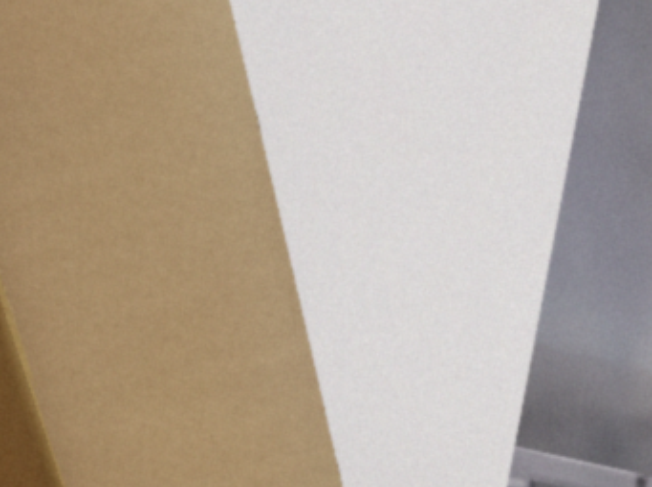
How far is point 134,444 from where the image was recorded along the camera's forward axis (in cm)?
25.8

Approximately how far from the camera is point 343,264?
0.467m

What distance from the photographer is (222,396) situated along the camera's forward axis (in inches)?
10.09

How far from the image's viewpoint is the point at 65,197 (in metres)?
0.242

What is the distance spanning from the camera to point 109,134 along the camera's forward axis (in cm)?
24.0

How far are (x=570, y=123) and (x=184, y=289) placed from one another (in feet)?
1.221

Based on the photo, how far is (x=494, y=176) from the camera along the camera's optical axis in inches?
21.08

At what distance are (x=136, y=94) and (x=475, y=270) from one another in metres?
0.315

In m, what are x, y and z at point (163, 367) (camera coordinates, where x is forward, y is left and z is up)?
(0.254, 0.039, -0.030)

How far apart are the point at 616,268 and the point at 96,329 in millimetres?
1874

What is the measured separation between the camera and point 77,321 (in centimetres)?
24.9

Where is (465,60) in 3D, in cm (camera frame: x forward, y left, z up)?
(51.7, -6.5, 8.6)

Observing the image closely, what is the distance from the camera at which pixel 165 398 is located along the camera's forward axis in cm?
25.5

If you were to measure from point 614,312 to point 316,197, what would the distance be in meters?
1.671

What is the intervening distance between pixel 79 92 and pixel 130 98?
11mm

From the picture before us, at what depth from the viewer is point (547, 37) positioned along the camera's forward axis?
56.0cm

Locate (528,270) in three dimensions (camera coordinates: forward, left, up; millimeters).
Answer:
(558, -103, -14)
